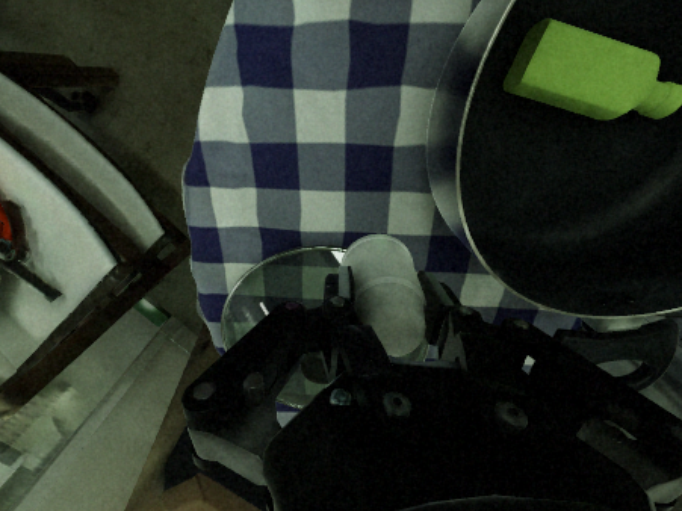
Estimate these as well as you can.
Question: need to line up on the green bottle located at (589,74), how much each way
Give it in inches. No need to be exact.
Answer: Roughly 6 inches right and 4 inches up.

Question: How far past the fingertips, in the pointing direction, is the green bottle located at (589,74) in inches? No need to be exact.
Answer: The green bottle located at (589,74): 4 inches.

